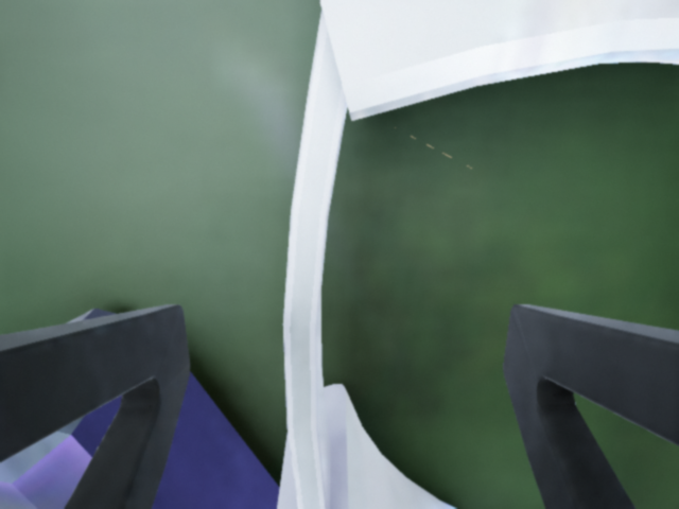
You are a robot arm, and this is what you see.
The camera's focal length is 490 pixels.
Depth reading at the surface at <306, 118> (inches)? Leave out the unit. 3.8
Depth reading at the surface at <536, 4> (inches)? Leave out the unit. 3.1
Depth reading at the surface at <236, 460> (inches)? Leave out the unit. 6.9
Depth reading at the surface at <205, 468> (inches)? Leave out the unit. 6.2
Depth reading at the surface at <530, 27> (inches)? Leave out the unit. 3.2
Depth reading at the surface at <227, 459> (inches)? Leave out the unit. 6.7
